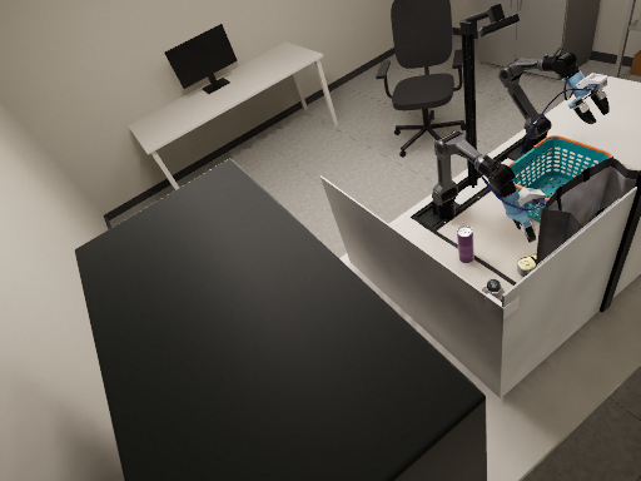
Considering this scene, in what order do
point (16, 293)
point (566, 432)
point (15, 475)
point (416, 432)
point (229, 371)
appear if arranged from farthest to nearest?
point (16, 293), point (566, 432), point (15, 475), point (229, 371), point (416, 432)

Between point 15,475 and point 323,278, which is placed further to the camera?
point 15,475

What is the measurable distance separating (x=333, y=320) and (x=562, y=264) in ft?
2.093

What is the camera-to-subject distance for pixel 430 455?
0.646 m

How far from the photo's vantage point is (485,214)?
1.749 meters

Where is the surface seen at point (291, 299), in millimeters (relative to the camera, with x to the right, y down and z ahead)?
(-64, 129, 902)

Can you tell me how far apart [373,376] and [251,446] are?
0.239 metres

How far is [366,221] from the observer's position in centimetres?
144.4

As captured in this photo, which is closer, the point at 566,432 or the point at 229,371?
the point at 229,371

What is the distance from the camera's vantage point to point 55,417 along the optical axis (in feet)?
4.368

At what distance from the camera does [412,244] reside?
1.231m

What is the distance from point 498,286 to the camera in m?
1.306

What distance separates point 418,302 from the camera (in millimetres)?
1466

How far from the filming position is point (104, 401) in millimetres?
1711

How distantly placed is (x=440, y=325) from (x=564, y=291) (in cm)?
40.1

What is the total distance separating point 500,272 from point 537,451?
592mm

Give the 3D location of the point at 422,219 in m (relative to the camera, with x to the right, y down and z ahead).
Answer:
(0.455, -0.092, 1.857)
